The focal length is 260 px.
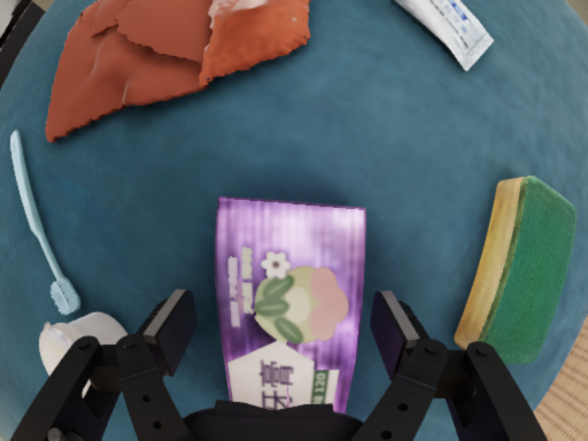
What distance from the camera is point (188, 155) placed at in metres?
0.136

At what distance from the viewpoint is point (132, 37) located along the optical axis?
4.51 inches

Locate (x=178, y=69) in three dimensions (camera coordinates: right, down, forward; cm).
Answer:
(-6.8, -8.9, 12.6)

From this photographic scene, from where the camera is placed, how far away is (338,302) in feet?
0.314

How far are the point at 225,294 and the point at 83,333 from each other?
10.0 cm

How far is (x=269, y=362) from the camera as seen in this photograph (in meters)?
0.096

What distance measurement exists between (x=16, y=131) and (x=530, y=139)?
43.3cm

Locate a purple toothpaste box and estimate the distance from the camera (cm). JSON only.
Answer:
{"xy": [261, 284], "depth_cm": 9.6}

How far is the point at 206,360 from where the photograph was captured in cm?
13.8

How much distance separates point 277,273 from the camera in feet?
0.315

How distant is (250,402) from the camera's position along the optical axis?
0.097 metres

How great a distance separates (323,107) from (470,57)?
0.116 m

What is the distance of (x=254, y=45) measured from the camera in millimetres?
121

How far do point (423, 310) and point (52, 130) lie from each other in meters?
0.286

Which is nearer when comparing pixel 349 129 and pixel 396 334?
pixel 396 334

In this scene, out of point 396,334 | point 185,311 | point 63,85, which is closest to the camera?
point 396,334

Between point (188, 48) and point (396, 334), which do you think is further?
point (188, 48)

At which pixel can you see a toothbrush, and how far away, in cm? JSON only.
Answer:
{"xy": [72, 304], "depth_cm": 12.9}

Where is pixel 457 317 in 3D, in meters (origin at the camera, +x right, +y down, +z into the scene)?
(0.103, 0.061, 0.135)
